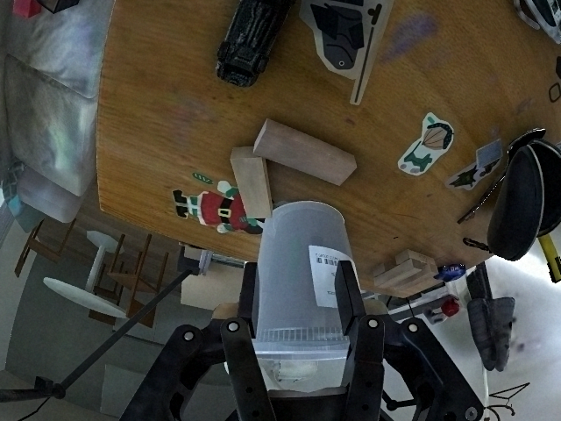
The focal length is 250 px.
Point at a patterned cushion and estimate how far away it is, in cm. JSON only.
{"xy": [10, 195], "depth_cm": 87.4}
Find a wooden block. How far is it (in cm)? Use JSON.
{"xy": [255, 190], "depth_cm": 20.8}
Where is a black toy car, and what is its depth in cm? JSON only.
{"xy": [258, 15], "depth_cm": 9.7}
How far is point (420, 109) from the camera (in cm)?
15.2
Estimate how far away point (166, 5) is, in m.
0.100
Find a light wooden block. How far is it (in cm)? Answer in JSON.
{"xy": [382, 282], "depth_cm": 33.9}
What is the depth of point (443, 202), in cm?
23.3
